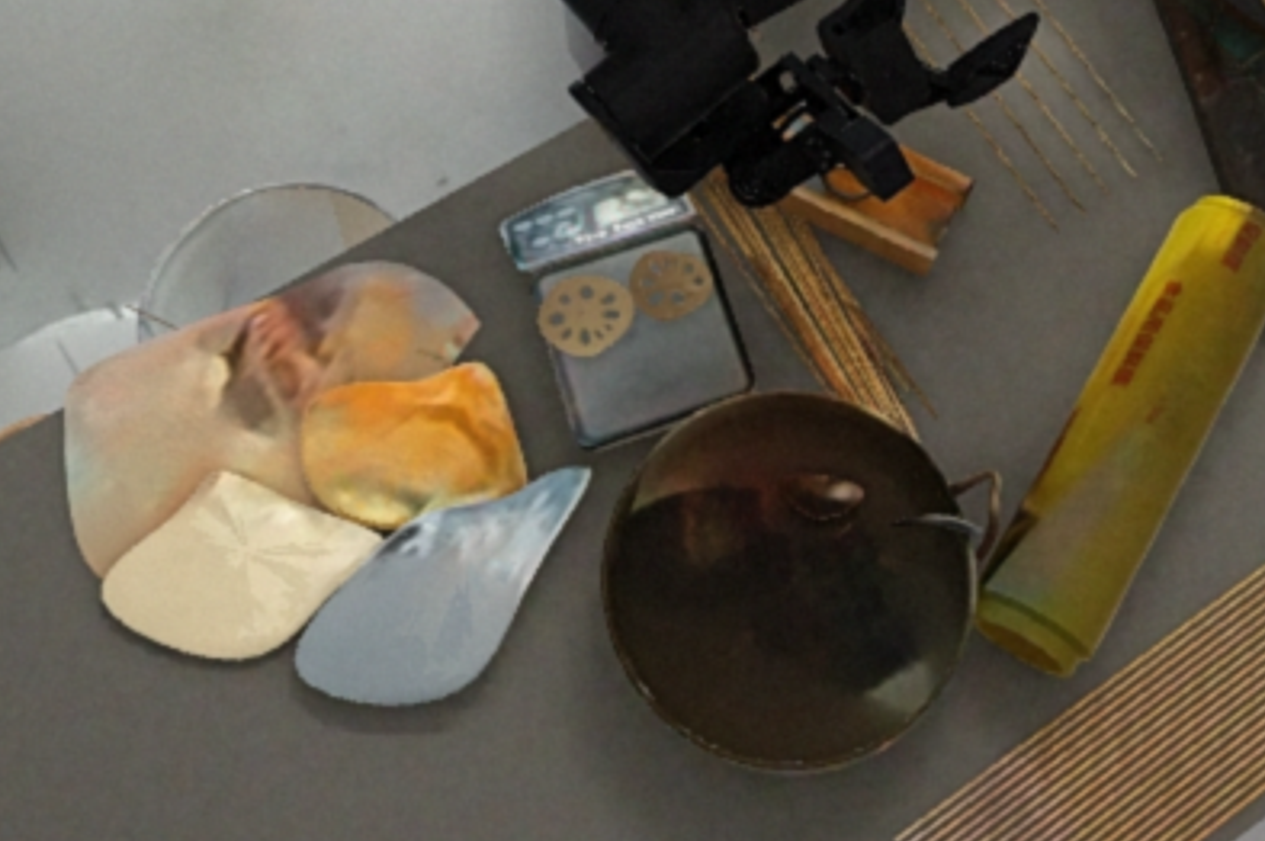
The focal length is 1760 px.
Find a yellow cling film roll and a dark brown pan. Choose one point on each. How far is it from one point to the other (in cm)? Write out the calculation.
Yellow cling film roll: at (1041, 617), depth ≈ 134.7 cm
Dark brown pan: at (791, 502), depth ≈ 139.8 cm
Gap across the image ≈ 20.8 cm
Depth gap = 139.8 - 134.7 = 5.1 cm
Straight-line distance = √(gap across the image² + depth gap²) = √(20.8² + 5.1²) = 21.4 cm
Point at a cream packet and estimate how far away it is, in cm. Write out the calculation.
Position in the image: (207, 576)
Opposite edges: (160, 643), (299, 504)
Apparent span = √((299 - 160)² + (643 - 504)²) = 197 px
Actual span ≈ 14.6 cm
Depth = focal length · actual span / apparent span = 1760 · 14.6 / 197 = 130.4 cm
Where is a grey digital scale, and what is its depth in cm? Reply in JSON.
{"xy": [630, 219], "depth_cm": 149.8}
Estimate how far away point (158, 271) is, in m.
1.910
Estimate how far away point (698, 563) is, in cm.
138.4
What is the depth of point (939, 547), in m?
1.406
